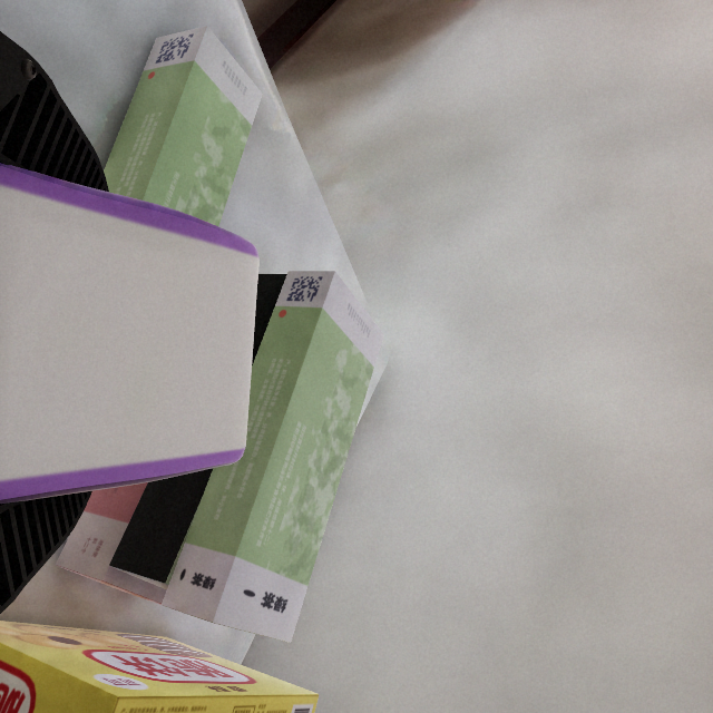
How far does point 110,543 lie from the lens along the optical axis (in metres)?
0.336

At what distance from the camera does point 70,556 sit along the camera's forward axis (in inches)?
13.48

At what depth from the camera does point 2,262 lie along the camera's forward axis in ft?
0.406

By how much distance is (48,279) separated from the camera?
13.3 centimetres

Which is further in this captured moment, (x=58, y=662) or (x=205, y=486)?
(x=205, y=486)

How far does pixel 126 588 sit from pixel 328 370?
0.153 metres

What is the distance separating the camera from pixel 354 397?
1.279 ft

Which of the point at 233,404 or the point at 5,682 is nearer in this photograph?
the point at 233,404

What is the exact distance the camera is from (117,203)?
0.148 metres

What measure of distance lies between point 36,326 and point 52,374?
0.010 meters

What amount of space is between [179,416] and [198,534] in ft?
0.554

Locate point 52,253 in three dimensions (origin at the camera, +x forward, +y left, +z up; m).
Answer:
(0.133, 0.061, 0.021)

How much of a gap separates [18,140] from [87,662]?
0.230 m

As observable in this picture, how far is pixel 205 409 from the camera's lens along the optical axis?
175 mm

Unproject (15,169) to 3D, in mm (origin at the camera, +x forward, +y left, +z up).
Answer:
(127, 65, 36)

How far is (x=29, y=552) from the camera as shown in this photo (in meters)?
0.142

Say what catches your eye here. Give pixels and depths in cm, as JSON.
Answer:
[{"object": "green box", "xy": [337, 352], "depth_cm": 36.9}, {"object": "black box", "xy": [159, 546], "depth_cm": 32.2}]

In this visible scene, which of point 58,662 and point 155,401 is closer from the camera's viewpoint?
point 155,401
